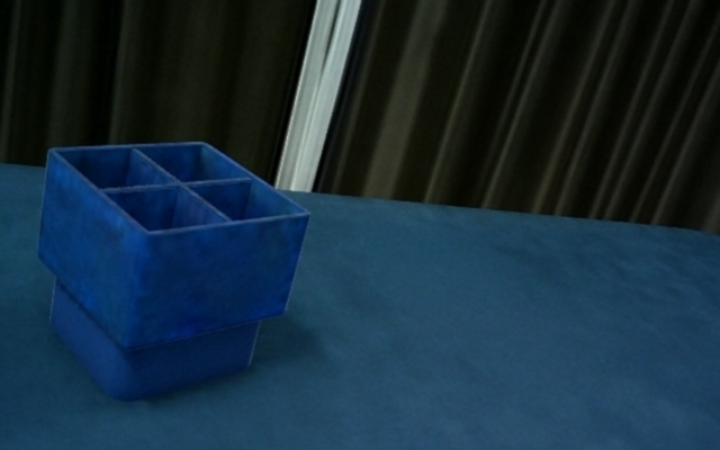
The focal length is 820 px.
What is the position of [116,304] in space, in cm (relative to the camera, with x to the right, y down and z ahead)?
(-7.3, 2.4, 24.4)

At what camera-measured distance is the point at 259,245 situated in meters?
0.262

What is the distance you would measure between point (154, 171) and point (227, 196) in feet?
0.085

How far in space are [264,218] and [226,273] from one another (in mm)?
21

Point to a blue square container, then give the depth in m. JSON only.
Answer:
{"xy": [168, 307], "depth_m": 0.247}

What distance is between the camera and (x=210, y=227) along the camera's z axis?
0.801 feet

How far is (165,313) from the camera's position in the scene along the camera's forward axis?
0.813 ft

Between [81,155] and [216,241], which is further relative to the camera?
[81,155]

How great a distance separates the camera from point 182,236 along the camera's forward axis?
9.37 inches

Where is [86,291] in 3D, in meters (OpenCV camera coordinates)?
(-0.086, 0.021, 0.257)

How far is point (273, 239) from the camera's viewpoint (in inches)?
10.42

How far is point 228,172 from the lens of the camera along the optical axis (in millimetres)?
297

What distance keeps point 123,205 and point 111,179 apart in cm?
3.3

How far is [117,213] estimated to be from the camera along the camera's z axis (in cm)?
23.8

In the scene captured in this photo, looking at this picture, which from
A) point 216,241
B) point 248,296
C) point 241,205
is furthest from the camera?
point 241,205

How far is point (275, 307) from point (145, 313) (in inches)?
2.05

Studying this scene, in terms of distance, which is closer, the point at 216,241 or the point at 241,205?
the point at 216,241

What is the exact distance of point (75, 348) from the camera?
0.274m
